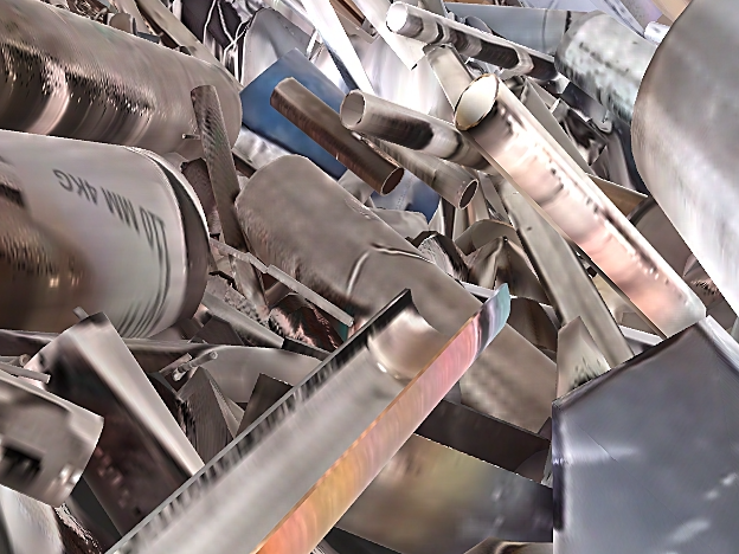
Query: What's the additional depth of the spot at pixel column 107, row 72 compared with the spot at pixel column 161, row 270?
Result: That's about 9.7 cm.
Query: What's the additional depth of the spot at pixel column 128, row 180 compared with the spot at pixel column 664, row 385?
Result: That's about 14.1 cm.
Query: What's the additional depth of the spot at pixel column 548, row 50 compared with the spot at pixel column 631, row 520?
Result: That's about 75.3 cm.
Query: From the camera, how far is the long straight conduit located at column 548, row 182?
Result: 35.5 cm from the camera.
Query: Estimate the distance from the camera to the spot at pixel column 539, row 496.
Result: About 31.6 cm from the camera.
